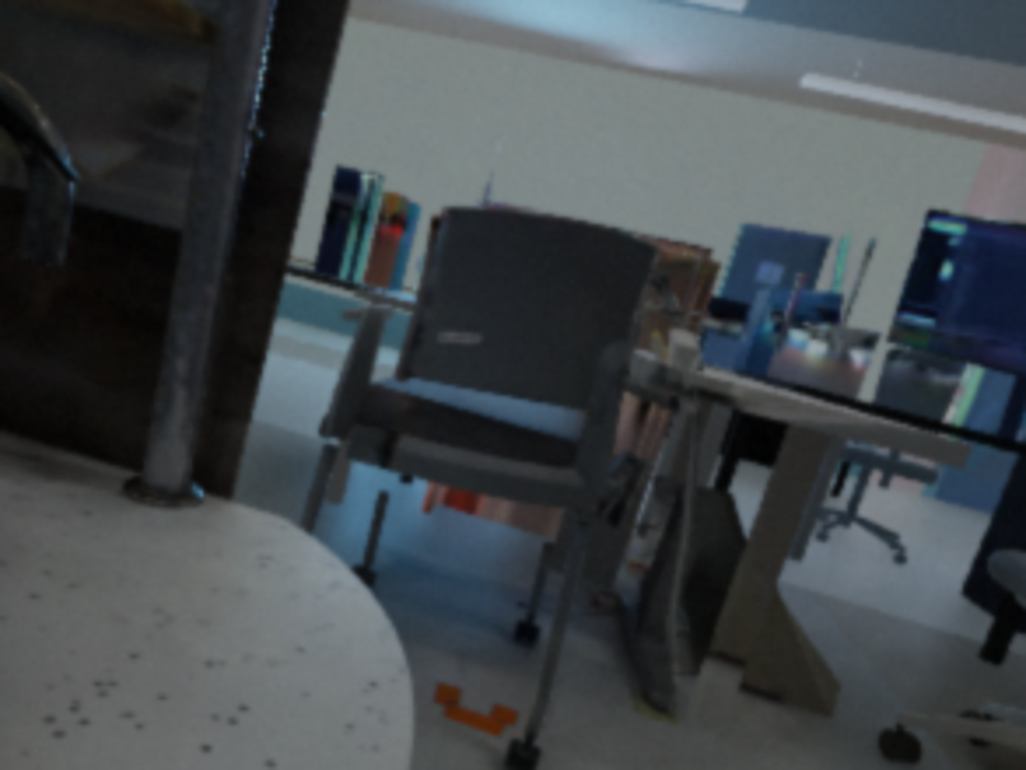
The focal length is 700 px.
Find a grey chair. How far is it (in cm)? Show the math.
Location: (470, 414)
Endpoints: (474, 492), (542, 213)
Size in pixels = sqrt((542 - 474)**2 + (492 - 213)**2) = 287 px
Physical size ~ 41.0 cm
Distance = focal length * physical size / size in pixels = 700 * 41.0 / 287 = 100.0 cm
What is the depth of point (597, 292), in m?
0.91
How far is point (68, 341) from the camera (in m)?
0.42
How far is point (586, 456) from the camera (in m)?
1.04
